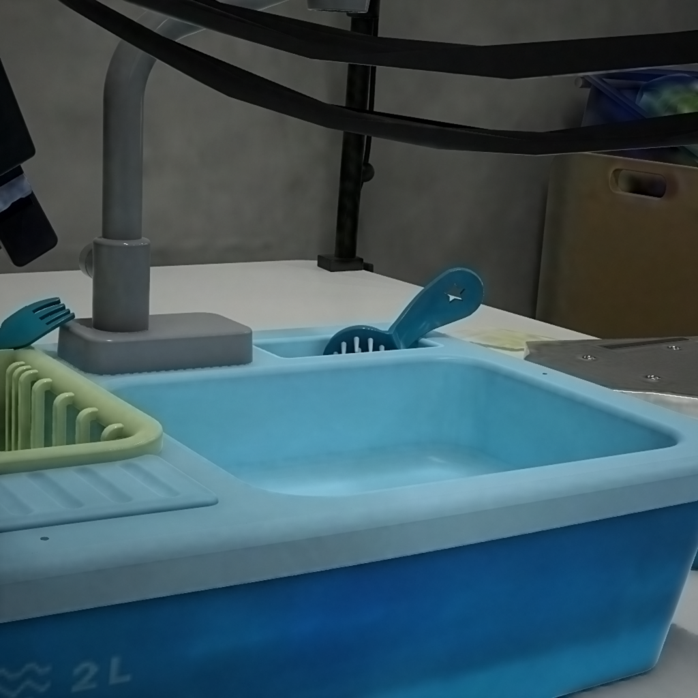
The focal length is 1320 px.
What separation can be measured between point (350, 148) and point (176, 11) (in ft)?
3.978

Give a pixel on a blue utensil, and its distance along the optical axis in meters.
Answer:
(423, 309), 0.701 meters

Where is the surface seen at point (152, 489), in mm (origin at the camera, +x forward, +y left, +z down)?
(427, 63, 45)

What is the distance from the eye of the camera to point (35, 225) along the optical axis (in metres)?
0.557

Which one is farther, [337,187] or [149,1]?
[337,187]

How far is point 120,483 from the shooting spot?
0.427 metres

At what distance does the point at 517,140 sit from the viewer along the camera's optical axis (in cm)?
24.5

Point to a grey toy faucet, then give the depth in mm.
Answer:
[151,339], 587 mm

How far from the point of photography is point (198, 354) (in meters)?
0.600

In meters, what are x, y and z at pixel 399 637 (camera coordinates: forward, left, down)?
(0.458, -0.017, 0.100)

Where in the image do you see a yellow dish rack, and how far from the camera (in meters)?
(136,425), 0.480 meters

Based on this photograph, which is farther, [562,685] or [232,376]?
[232,376]

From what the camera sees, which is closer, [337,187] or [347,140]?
[347,140]

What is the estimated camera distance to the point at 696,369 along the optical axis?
1.010m

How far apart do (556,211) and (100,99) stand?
2.082ft

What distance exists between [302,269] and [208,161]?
0.159m

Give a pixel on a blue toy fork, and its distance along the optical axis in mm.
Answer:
[33,328], 592 mm

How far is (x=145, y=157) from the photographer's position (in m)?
1.422

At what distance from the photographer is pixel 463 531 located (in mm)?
444

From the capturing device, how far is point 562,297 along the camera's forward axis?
172.5 centimetres

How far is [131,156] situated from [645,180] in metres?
1.170
